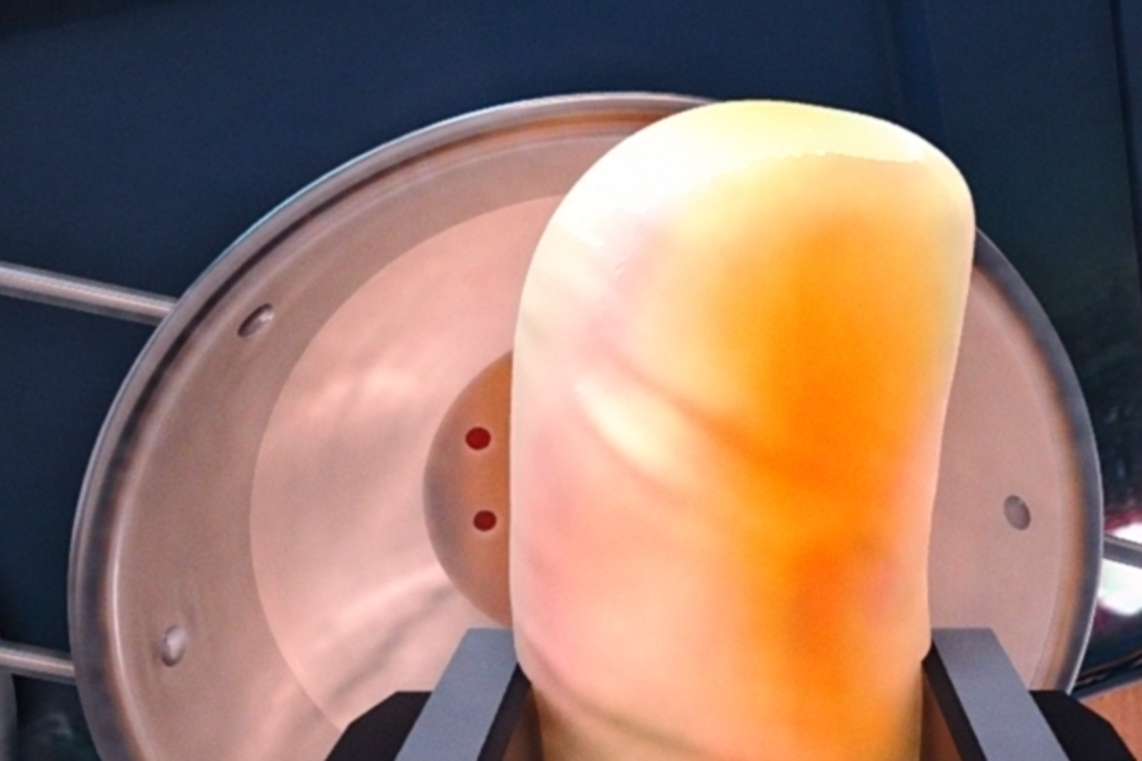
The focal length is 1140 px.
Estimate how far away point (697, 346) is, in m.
0.070
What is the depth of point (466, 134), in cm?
9.3
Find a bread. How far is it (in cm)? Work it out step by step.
Position in the image: (727, 719)
Edges: (511, 473), (930, 517)
Size in pixels = √((930 − 511)² + (517 − 473)²) = 421 px
Actual size ≈ 3.0 cm
Distance from the camera = focal length × actual size ÷ size in pixels = 1140 × 3.0 ÷ 421 = 8.1 cm
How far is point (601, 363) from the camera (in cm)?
7.2
